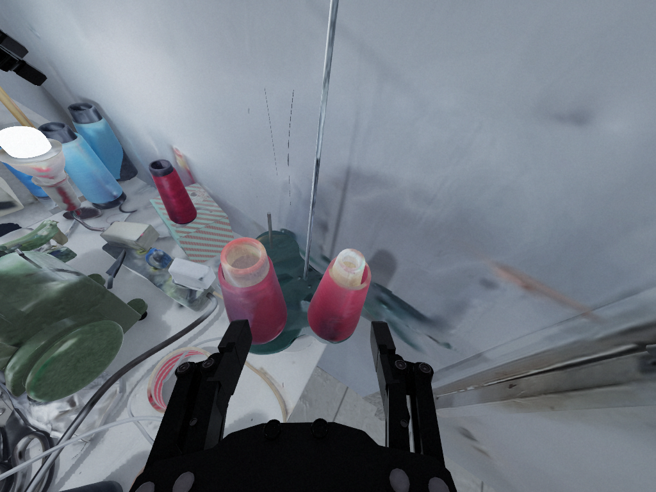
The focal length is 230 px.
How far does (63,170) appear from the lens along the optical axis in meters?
0.38

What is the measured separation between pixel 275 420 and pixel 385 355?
0.05 meters

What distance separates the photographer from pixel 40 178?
0.37 m

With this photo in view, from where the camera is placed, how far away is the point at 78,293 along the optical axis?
297 millimetres

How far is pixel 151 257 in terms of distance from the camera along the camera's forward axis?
1.399 feet

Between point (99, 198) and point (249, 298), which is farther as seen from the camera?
point (99, 198)

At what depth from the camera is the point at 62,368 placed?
28.0 centimetres

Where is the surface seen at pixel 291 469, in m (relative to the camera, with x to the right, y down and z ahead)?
(-0.010, 0.065, 0.068)

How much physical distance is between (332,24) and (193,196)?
0.45m

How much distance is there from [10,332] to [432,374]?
1.355 ft

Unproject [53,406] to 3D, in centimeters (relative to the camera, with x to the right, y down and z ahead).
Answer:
(-38.2, 22.3, 32.5)

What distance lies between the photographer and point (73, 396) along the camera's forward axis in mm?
337

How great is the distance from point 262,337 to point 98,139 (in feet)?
1.99

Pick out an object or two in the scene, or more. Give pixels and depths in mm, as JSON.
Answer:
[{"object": "masking tape roll", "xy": [154, 388], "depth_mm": 341}, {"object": "green overlock machine", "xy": [63, 328], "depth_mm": 280}, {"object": "lit white bulb lamp", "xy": [29, 159], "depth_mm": 340}, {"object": "large red thread cone", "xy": [331, 311], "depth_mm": 279}, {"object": "small red thread cone", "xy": [169, 182], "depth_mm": 379}]

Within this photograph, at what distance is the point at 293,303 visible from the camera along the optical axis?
1.259ft

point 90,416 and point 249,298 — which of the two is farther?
point 90,416

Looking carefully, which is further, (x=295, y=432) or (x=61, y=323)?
(x=61, y=323)

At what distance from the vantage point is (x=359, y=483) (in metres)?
0.07
